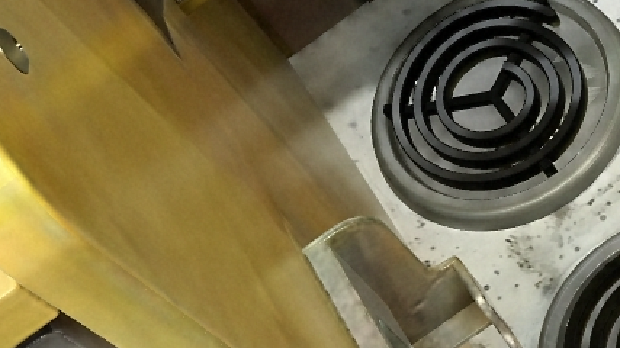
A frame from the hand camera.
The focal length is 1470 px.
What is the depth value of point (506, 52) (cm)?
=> 72.9
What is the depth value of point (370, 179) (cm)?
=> 74.2
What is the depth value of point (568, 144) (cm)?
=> 69.2
